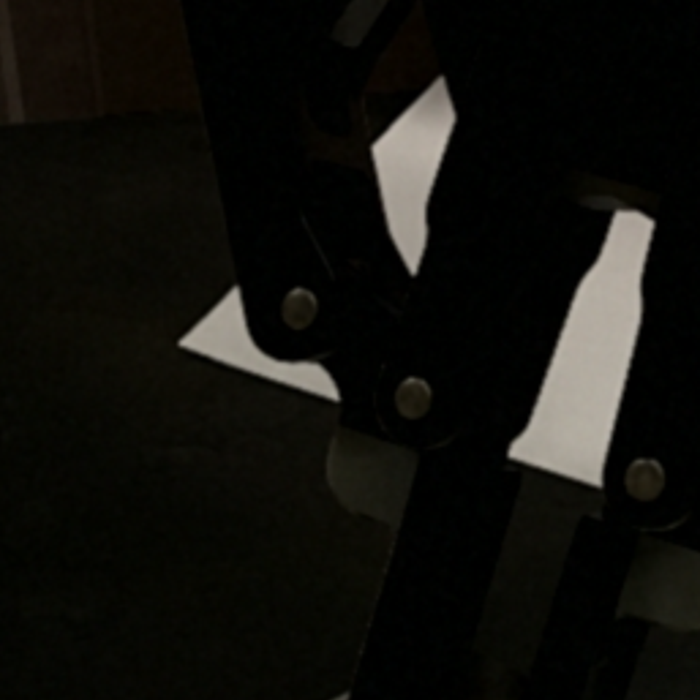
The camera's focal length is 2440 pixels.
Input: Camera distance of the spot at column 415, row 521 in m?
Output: Roughly 0.298 m.
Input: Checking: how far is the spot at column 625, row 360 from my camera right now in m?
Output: Roughly 0.611 m.
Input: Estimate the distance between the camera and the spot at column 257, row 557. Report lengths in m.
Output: Roughly 0.562 m.
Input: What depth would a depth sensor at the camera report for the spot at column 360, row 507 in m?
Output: Roughly 0.304 m.
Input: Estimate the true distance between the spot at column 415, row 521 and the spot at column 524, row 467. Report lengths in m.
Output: Roughly 0.288 m.
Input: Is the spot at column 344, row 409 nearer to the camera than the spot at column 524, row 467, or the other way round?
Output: The spot at column 344, row 409.
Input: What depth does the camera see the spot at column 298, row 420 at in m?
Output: Roughly 0.599 m.
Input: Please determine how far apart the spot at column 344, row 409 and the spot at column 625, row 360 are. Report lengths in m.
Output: Roughly 0.314 m.
